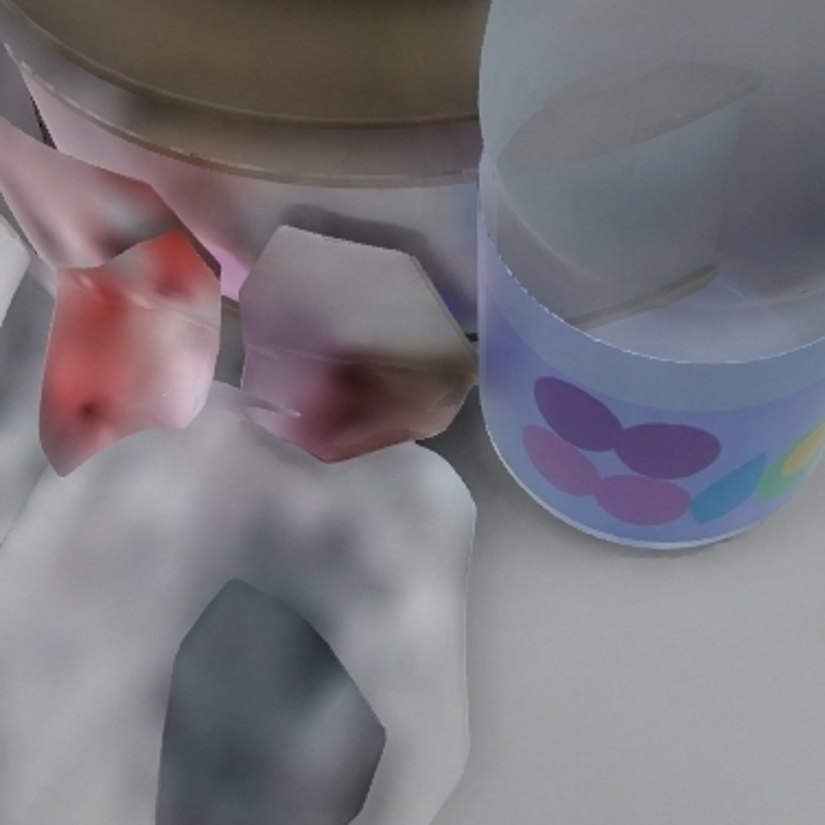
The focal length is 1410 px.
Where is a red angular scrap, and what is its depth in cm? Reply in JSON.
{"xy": [163, 307], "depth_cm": 24.9}
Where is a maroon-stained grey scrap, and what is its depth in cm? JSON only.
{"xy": [405, 346], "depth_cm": 25.7}
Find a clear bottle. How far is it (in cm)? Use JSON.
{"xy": [633, 38], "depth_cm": 15.7}
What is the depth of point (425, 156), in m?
0.23
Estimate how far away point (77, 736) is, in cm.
25.3
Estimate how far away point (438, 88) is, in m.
0.23
